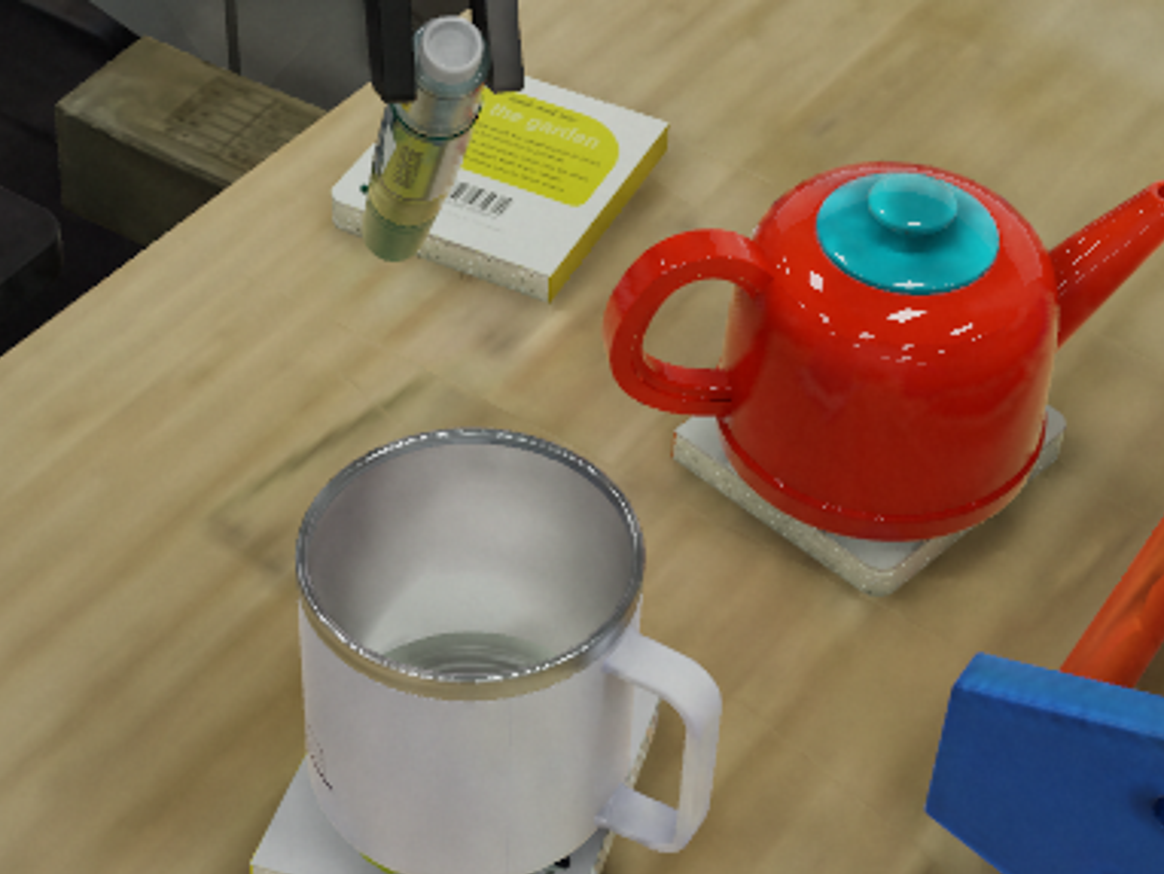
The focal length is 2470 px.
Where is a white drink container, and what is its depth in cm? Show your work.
Position in the image: (425, 750)
Edges: (302, 662), (654, 642)
Size in the image = √((654 - 302)² + (662 - 642)²) = 353 px
Physical size ≈ 9.1 cm
Distance from the camera = focal length · physical size / size in the image = 2470 · 9.1 / 353 = 63.7 cm
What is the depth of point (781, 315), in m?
0.745
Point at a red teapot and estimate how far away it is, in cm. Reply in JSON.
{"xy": [830, 415], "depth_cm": 74.8}
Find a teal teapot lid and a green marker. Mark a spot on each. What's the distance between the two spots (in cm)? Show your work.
Teal teapot lid: pixel (866, 220), depth ≈ 75.6 cm
Green marker: pixel (418, 181), depth ≈ 57.9 cm
Offset in the image plane ≈ 11.4 cm
Depth offset = 75.6 - 57.9 = 17.7 cm
Straight-line distance = √(offset in the image plane² + depth offset²) = √(11.4² + 17.7²) = 21.1 cm
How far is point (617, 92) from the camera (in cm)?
96.0
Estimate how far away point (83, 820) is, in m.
0.699
